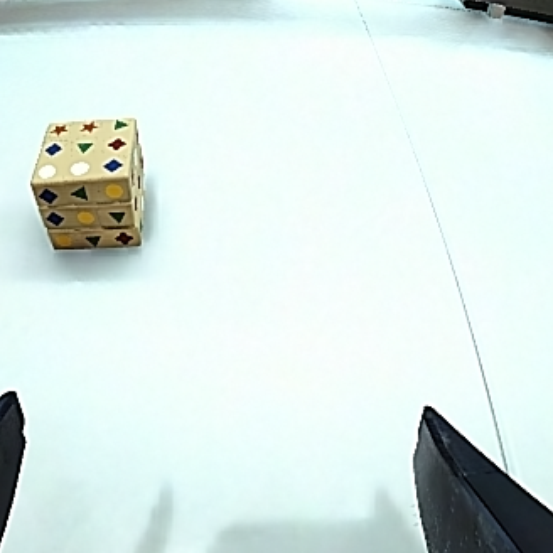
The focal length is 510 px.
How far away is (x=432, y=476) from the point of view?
0.094m

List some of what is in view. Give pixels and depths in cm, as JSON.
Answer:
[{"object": "wooden cube", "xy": [90, 198], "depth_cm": 26.8}]

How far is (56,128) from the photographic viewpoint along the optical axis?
0.927 ft

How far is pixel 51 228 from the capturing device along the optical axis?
0.285 m

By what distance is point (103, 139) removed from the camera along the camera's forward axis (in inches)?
10.97

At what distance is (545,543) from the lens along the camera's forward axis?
0.064 meters

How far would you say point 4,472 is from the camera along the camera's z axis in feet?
0.301

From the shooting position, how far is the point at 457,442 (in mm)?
93

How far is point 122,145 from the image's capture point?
0.904 ft
